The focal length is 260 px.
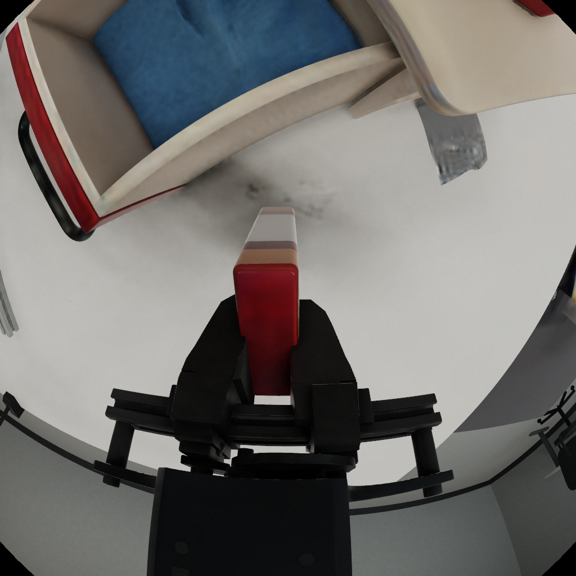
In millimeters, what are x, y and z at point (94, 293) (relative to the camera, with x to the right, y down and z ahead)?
(-166, 5, 184)

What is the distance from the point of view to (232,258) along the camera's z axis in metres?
0.173

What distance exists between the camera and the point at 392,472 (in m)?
0.362

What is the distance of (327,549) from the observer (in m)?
0.021

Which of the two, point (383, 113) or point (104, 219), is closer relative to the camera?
point (104, 219)

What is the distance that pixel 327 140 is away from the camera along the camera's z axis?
137 mm

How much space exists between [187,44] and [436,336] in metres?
0.271

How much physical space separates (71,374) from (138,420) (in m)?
0.295

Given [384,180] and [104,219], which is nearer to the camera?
[104,219]

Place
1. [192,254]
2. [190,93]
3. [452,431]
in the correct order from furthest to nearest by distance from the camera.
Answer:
1. [452,431]
2. [192,254]
3. [190,93]

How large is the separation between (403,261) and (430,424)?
5.26 inches

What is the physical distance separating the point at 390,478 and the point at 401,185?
1.623 feet

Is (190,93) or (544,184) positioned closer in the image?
(190,93)

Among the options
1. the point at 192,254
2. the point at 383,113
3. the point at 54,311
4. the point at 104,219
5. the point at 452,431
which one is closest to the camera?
the point at 104,219

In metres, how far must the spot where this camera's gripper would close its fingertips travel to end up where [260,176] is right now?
0.092

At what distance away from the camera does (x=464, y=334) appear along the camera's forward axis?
210 mm

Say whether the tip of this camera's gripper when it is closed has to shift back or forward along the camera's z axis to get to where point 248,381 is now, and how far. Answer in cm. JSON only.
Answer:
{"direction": "back", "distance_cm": 2.1}

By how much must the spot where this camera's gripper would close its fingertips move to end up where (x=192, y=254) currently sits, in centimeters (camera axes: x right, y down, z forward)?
(-6.0, -3.4, 7.2)

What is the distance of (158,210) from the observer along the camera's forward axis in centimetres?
15.5

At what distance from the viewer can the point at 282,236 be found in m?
0.085

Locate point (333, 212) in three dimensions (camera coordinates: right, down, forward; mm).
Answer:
(28, -47, 159)

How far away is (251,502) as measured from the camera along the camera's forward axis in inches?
1.03

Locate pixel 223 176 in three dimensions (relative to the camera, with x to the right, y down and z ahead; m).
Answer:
(-0.039, -0.067, 0.147)

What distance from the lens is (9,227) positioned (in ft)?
0.488

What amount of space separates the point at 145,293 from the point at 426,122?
0.233 meters

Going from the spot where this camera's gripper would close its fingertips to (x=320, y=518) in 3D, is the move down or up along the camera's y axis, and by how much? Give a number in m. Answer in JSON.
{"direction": "down", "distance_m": 0.018}

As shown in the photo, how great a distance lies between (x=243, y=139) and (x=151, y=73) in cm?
6.4
